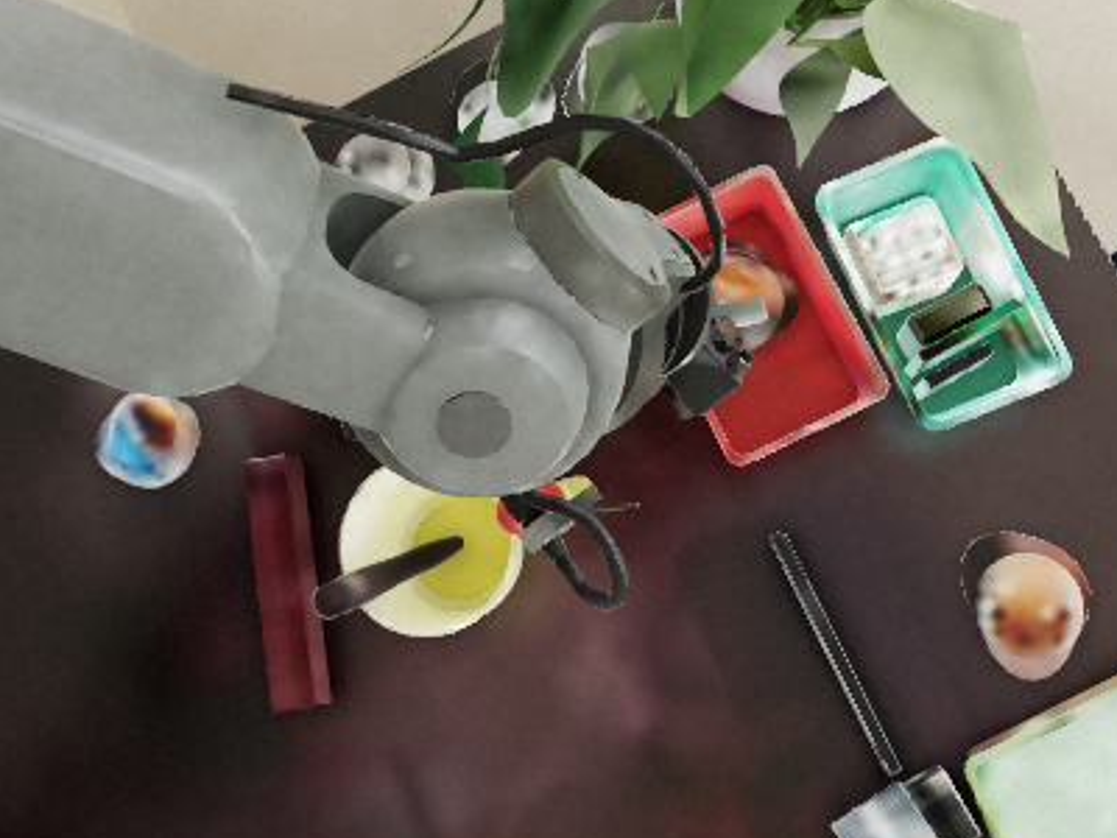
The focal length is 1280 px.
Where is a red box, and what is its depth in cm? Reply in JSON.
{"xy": [791, 384], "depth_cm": 74.6}
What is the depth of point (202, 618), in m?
0.771
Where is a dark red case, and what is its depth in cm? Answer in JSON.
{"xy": [308, 663], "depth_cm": 72.6}
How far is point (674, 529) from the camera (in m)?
0.742
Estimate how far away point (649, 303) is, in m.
0.376
